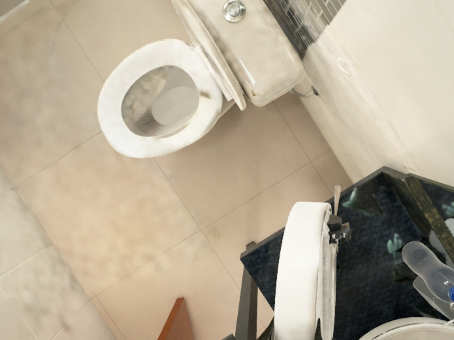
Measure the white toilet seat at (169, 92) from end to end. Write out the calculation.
Real size ≈ 42.9 cm
Opposite edges: (103, 133), (208, 70)
Size in the image = √((208 - 103)² + (133 - 70)²) = 122 px
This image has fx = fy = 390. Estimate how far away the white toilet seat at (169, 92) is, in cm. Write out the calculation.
Distance = focal length · real size / size in the image = 390 · 42.9 / 122 = 137.1 cm
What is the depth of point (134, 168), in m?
1.786
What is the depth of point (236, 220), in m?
1.793
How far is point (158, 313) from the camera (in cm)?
183.8
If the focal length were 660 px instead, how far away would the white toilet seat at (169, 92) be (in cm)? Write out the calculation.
Distance = focal length · real size / size in the image = 660 · 42.9 / 122 = 232.1 cm
